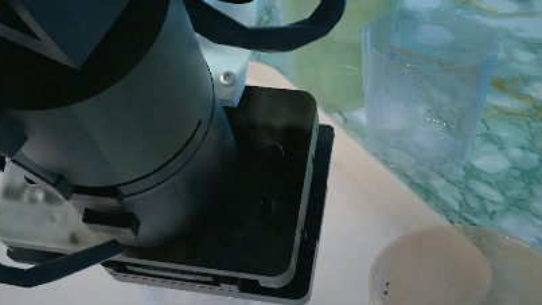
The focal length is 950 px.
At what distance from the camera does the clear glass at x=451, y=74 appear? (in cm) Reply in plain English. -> The camera depth at the clear glass at x=451, y=74 is 49.3 cm.
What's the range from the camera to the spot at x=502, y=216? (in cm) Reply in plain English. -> The z-distance from the camera to the spot at x=502, y=216 is 51.6 cm.
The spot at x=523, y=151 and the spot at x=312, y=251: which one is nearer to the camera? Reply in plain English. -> Looking at the spot at x=523, y=151 and the spot at x=312, y=251, what sits nearer the lens is the spot at x=312, y=251.
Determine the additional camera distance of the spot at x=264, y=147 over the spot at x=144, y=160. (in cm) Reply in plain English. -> Subtracting the depth of the spot at x=144, y=160 from that of the spot at x=264, y=147 gives 6.8 cm.
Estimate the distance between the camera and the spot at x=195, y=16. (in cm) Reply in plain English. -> The camera sees the spot at x=195, y=16 at a depth of 27.0 cm.
